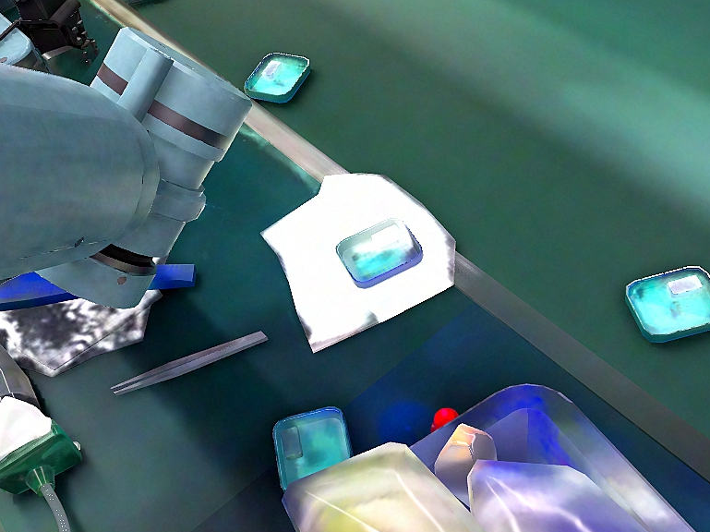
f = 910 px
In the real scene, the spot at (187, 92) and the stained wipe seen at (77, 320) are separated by 236 mm, point to point.
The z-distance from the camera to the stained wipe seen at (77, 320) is 544 mm.
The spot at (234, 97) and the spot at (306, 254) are 188 mm apart.
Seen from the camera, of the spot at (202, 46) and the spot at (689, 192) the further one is the spot at (202, 46).
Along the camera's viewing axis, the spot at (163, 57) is 343 mm out.
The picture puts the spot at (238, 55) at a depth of 693 mm.
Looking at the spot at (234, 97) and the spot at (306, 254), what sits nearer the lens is the spot at (234, 97).
